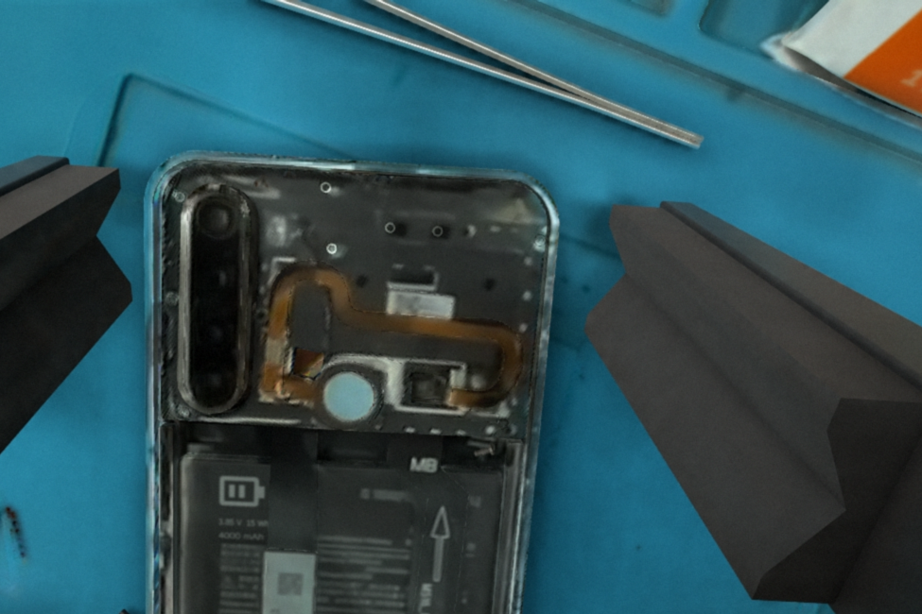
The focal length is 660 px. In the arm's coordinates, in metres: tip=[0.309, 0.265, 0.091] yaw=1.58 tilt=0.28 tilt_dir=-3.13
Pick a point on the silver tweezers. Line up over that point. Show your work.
Silver tweezers: pixel (364, 27)
Going straight down, the gripper lands at: (366, 232)
Gap right in the image ≈ -0.003 m
Gap up in the image ≈ 0.034 m
Image right, in the arm's axes = (cos(yaw), sin(yaw)) = (cos(1.58), sin(1.58)) = (-0.009, 1.000)
Image up, in the arm's axes = (-sin(yaw), cos(yaw)) = (-1.000, -0.009)
Move = gap right · image right + gap up · image up = -0.003 · (-0.009, 1.000) + 0.034 · (-1.000, -0.009) = (-0.034, -0.003) m
Target = tip + move = (0.309, 0.265) + (-0.034, -0.003) = (0.275, 0.262) m
Distance to move = √((-0.034)² + (-0.003)²) = 0.034 m
Lined up already (within 0.02 m)? 0.034 ≥ 0.02, so no
